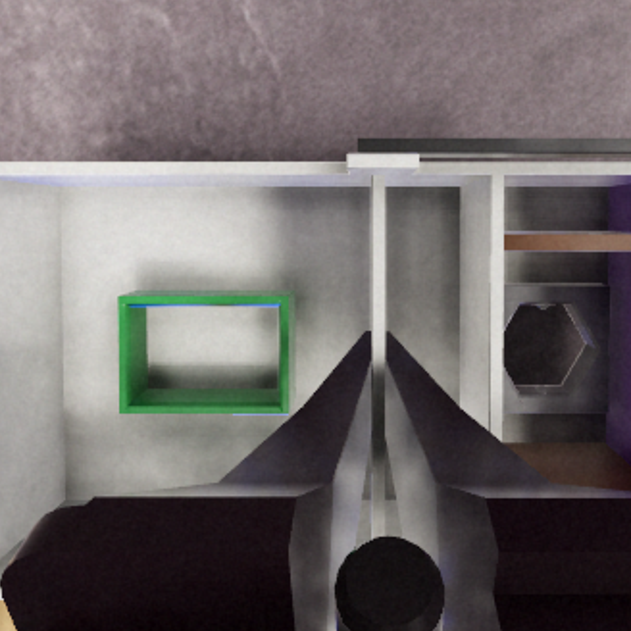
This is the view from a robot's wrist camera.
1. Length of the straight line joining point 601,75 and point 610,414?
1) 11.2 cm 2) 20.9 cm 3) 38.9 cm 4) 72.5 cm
1
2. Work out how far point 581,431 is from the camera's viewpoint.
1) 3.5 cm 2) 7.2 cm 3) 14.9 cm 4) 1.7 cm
3
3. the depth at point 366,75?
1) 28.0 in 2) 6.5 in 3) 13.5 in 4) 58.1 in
2
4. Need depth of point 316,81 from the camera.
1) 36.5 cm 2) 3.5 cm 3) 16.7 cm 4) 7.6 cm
3
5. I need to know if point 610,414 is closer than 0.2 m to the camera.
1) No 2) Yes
2
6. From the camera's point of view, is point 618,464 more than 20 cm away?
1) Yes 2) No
2
